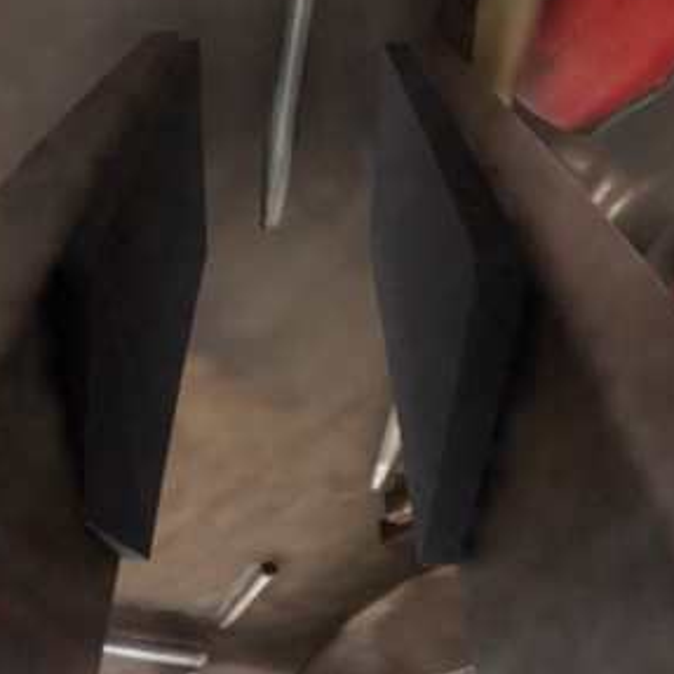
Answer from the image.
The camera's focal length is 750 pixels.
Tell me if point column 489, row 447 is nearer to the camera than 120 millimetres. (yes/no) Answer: yes
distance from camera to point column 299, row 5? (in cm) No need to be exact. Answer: roughly 7 centimetres
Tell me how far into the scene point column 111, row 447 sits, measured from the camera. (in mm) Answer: roughly 46 millimetres
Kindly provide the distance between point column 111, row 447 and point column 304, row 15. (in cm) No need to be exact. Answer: roughly 5 centimetres
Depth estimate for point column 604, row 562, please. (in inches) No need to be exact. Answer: roughly 1 inch
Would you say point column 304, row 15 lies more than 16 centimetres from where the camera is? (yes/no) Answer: no
